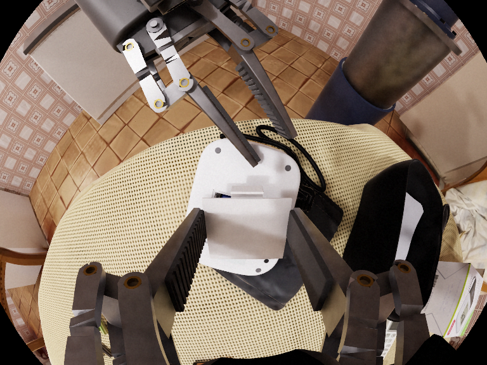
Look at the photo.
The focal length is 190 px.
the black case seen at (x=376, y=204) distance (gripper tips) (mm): 164
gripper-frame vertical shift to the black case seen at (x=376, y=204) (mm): down: 16
